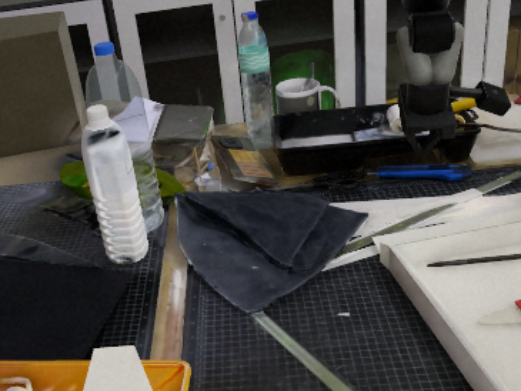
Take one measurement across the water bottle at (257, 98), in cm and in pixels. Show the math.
Physical size ~ 24.8 cm
Edge pixels: (250, 11), (261, 148)
Size in the image = sqrt((261 - 250)**2 + (148 - 11)**2) = 137 px
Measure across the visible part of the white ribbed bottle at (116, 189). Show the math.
Physical size ~ 6.0 cm
Edge pixels: (92, 195), (136, 185)
Size in the image = sqrt((136 - 92)**2 + (195 - 185)**2) = 45 px
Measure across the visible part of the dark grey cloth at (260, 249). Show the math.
Physical size ~ 21.8 cm
Edge pixels: (184, 254), (345, 244)
Size in the image = sqrt((345 - 184)**2 + (254 - 244)**2) = 161 px
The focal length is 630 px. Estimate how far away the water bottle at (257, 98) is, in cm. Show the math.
Distance from the camera = focal length * physical size / size in the image = 630 * 24.8 / 137 = 114.0 cm
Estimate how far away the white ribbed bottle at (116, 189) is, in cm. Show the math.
Distance from the camera = focal length * physical size / size in the image = 630 * 6.0 / 45 = 84.0 cm
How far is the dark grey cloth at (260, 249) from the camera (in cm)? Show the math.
Distance from the camera = focal length * physical size / size in the image = 630 * 21.8 / 161 = 85.3 cm
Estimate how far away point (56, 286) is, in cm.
87.7
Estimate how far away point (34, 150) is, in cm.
132.7
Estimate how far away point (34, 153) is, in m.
1.32
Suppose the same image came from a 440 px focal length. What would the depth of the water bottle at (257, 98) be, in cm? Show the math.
Distance from the camera = focal length * physical size / size in the image = 440 * 24.8 / 137 = 79.6 cm
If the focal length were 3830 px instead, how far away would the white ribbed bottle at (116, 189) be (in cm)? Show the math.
Distance from the camera = focal length * physical size / size in the image = 3830 * 6.0 / 45 = 510.7 cm
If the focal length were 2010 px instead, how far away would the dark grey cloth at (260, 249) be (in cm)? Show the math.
Distance from the camera = focal length * physical size / size in the image = 2010 * 21.8 / 161 = 272.2 cm
